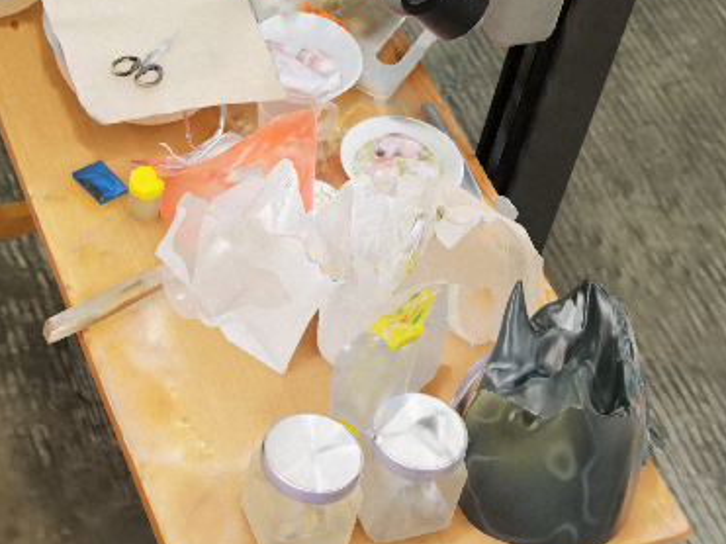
Estimate the distance between the camera and the black plastic bag near column 525, row 417.
~7.9 feet
Distance of the white plastic bag near column 231, row 257 from the lens?
~8.4 feet
Looking at this photo, what's the depth of the beige sheet near column 210, row 61?
~9.0 feet
Taking depth into account, what's the distance between the beige sheet near column 210, row 61 and the point at column 65, row 323?
~1.4 feet
